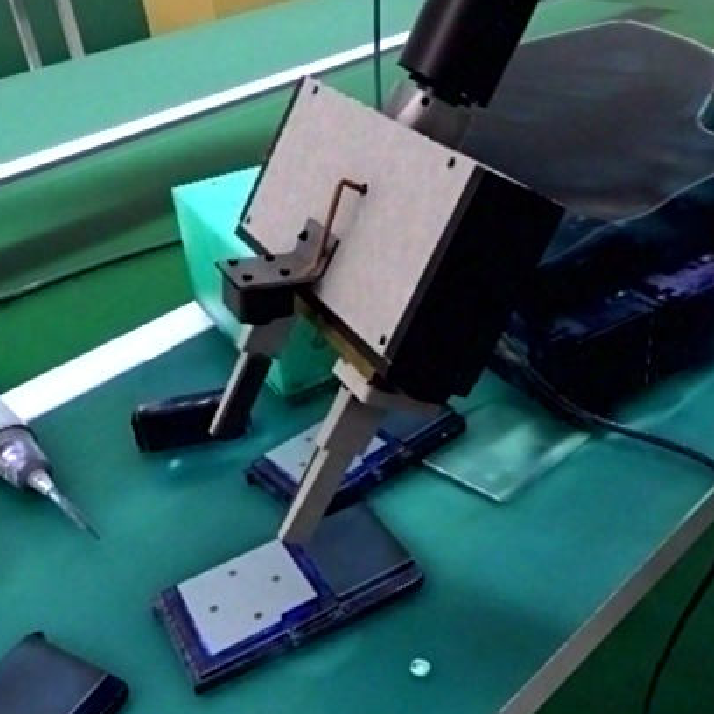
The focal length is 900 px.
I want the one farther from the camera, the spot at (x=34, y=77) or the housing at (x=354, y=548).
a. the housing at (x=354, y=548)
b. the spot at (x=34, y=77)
b. the spot at (x=34, y=77)
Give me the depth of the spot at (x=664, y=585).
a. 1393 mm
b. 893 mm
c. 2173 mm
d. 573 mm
a. 1393 mm
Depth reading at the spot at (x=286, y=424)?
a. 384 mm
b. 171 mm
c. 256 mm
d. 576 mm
d. 576 mm
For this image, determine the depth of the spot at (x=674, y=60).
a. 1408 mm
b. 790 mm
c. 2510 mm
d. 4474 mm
b. 790 mm
